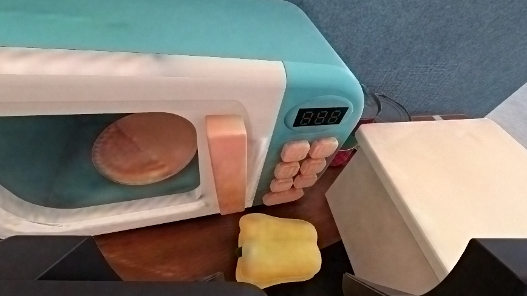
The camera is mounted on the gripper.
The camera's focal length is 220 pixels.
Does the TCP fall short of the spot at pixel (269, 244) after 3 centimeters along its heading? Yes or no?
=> No
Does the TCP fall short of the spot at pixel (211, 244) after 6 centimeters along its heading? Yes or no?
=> No
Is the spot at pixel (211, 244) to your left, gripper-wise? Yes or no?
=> Yes
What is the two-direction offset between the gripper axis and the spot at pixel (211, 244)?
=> Left: 5.9 centimeters and down: 1.1 centimeters
